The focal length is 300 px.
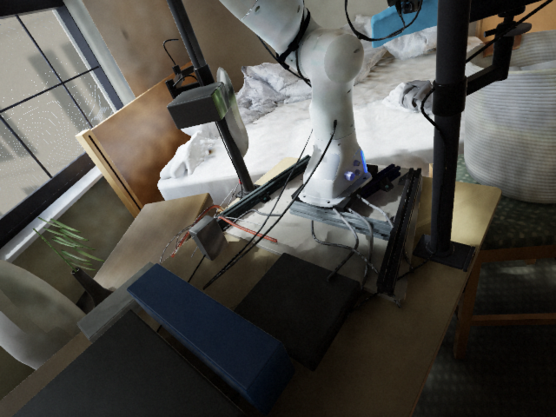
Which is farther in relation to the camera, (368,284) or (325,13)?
(325,13)

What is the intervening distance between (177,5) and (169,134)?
55.38 inches

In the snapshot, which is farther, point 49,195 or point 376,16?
point 49,195

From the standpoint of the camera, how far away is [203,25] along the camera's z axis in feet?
7.97

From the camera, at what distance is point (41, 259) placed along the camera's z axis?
1198mm

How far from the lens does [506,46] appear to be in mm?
454

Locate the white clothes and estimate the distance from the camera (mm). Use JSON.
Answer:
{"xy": [391, 102], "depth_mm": 1552}

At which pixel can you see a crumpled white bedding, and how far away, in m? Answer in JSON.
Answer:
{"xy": [179, 164], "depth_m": 1.537}

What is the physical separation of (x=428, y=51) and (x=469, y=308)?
180.8cm

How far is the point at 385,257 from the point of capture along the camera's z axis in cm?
63.8

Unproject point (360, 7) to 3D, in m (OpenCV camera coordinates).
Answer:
(0.603, -1.462, 2.215)

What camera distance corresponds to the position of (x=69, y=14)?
159.5cm

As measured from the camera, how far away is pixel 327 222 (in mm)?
808

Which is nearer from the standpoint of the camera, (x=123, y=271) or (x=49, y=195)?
(x=123, y=271)

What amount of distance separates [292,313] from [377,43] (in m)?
0.95

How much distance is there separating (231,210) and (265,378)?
0.54 m

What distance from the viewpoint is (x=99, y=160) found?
146.6cm

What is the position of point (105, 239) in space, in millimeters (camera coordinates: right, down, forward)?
(-850, 152, 1502)

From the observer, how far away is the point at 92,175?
1.52 meters
